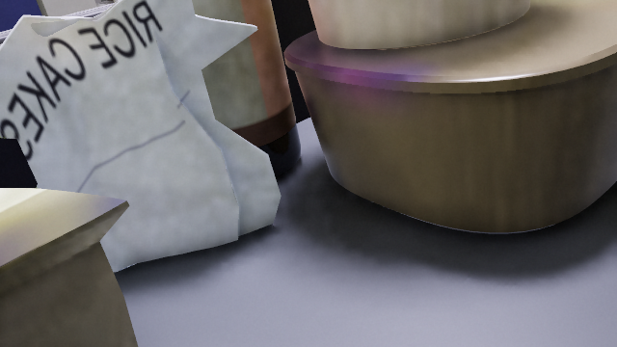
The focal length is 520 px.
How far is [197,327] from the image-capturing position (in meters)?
0.21

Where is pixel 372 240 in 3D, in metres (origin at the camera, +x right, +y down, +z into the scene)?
(0.029, 0.030, 0.236)

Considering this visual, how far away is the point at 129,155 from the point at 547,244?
17.9cm

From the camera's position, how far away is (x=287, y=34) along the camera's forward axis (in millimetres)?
379

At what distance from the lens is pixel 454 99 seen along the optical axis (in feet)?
0.62

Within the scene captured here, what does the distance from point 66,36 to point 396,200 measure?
15.6 centimetres

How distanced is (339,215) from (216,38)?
10.3cm

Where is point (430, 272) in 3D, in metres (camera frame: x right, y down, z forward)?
(0.049, 0.039, 0.209)

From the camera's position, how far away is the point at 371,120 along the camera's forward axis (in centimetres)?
22.4

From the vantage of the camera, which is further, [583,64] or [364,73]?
[364,73]

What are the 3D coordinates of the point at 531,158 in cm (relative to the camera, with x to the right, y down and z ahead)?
(8.3, -0.6, 19.5)

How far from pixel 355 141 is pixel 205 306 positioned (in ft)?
0.32

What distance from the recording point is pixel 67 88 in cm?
21.4

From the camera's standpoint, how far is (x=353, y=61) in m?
0.23

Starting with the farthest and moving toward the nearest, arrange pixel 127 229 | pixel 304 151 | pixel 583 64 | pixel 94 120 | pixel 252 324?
1. pixel 304 151
2. pixel 127 229
3. pixel 94 120
4. pixel 252 324
5. pixel 583 64

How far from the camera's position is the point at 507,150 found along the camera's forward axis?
0.19 m

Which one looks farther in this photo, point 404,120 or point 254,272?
point 254,272

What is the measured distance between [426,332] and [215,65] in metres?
0.17

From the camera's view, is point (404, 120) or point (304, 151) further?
point (304, 151)

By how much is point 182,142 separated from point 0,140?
0.12 metres

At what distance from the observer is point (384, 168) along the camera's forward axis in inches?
9.30

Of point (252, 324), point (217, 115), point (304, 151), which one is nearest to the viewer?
point (252, 324)

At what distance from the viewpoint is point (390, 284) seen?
20.6 cm
